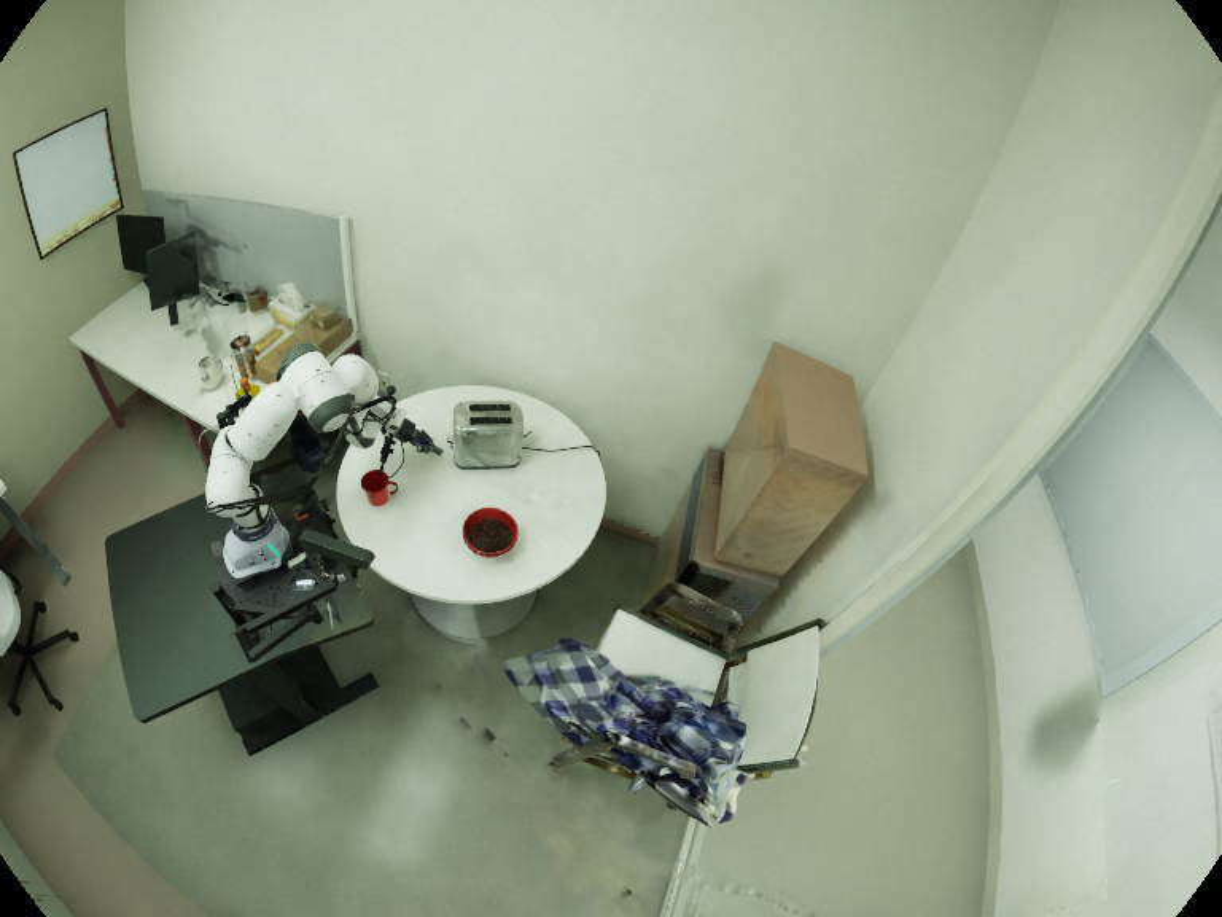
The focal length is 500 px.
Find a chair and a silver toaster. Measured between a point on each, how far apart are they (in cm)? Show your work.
Chair: at (770, 710), depth: about 123.9 cm
Silver toaster: at (500, 429), depth: about 153.7 cm
Difference across the image: about 112.8 cm
Depth difference = 153.7 - 123.9 = 29.8 cm
Straight-line distance = sqrt(difference across the image^2 + depth difference^2) = sqrt(112.8^2 + 29.8^2) = 116.7 cm
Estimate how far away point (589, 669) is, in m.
1.434
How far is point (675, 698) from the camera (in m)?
1.425
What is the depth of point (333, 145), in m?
1.437
